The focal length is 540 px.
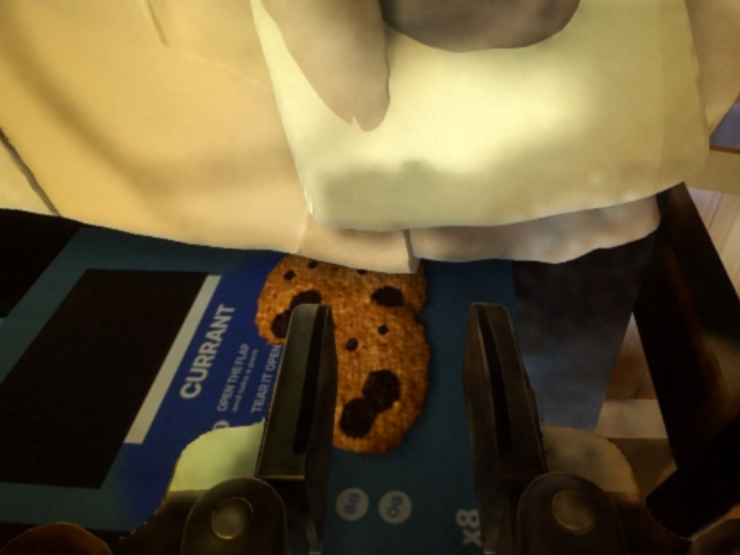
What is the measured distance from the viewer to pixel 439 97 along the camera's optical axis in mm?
158

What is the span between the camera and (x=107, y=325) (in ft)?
0.691

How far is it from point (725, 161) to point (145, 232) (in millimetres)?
1014

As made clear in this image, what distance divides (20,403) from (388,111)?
15.4 cm

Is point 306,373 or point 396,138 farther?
point 396,138

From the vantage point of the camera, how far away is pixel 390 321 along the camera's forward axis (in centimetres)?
20.0

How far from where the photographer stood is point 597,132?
14.5cm

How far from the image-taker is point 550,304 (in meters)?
0.257

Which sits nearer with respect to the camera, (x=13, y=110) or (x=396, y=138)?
(x=396, y=138)

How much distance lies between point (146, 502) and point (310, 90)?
0.419 feet

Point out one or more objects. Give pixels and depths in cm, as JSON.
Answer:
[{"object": "napkin", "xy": [604, 122], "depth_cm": 14.4}]

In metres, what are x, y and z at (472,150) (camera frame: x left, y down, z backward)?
(-0.030, -0.037, -0.159)

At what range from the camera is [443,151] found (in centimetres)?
16.5

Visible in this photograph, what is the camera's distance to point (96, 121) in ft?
0.629

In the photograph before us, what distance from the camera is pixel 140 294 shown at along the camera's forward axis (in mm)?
222

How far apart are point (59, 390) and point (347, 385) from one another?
0.323 ft

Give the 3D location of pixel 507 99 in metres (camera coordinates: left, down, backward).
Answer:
(-0.038, -0.050, -0.150)

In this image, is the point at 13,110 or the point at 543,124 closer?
the point at 543,124
